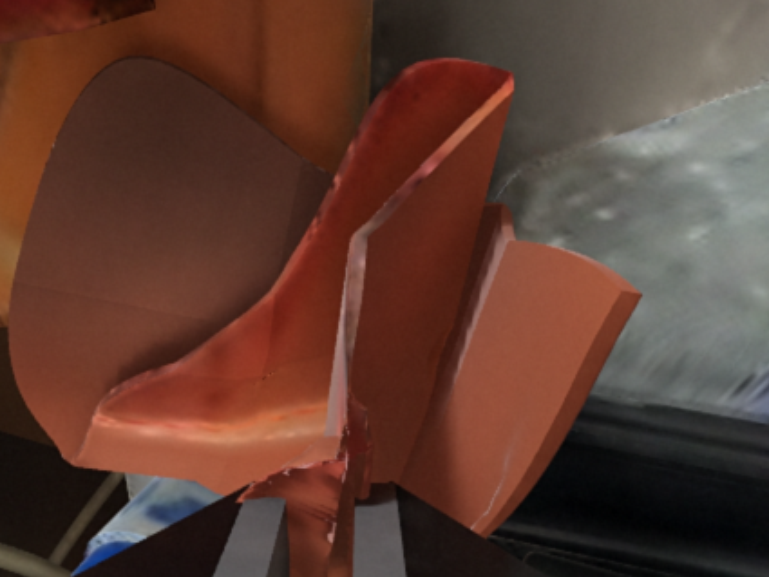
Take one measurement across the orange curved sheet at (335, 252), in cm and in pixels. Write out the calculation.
Real size: about 12.1 cm
Edges: (162, 477), (481, 63)
Size in pixels = sqrt((481 - 162)^2 + (477 - 63)^2) = 523 px
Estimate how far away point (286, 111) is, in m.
0.164
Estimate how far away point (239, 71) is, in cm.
15.8
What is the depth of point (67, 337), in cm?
18.4
